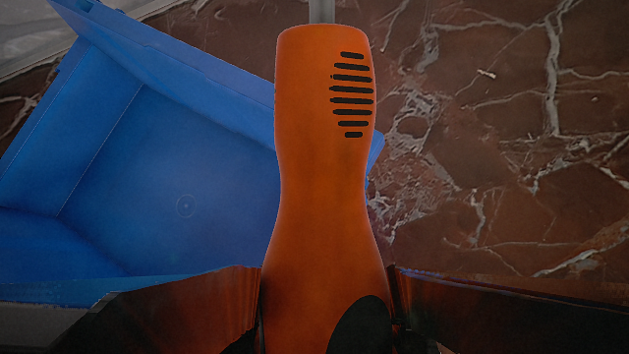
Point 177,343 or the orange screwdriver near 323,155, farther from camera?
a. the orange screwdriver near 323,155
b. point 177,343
a

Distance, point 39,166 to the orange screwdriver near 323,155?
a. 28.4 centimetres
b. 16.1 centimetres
a

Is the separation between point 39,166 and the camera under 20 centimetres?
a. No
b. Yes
a

